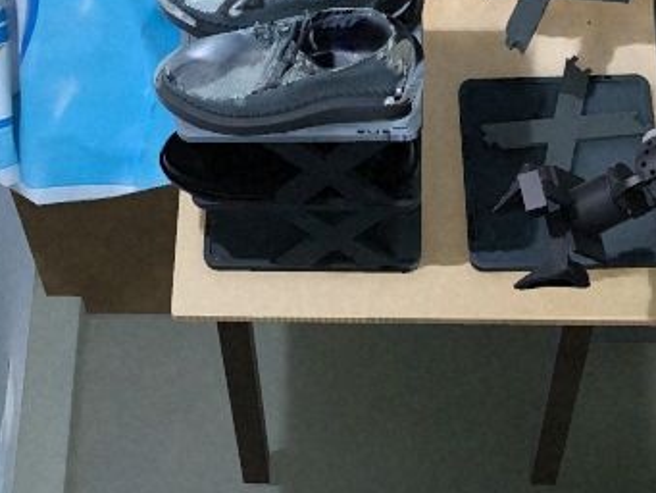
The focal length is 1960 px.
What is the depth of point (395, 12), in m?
2.129
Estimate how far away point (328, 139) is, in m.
2.112
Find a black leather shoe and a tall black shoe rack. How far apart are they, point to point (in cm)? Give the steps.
Black leather shoe: pixel (195, 81), depth ≈ 209.0 cm
Tall black shoe rack: pixel (304, 224), depth ≈ 228.8 cm
Difference in the image plane ≈ 20.7 cm
Depth difference = 228.8 - 209.0 = 19.8 cm
Distance = √(difference in the image plane² + depth difference²) = √(20.7² + 19.8²) = 28.6 cm
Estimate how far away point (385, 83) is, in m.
2.080
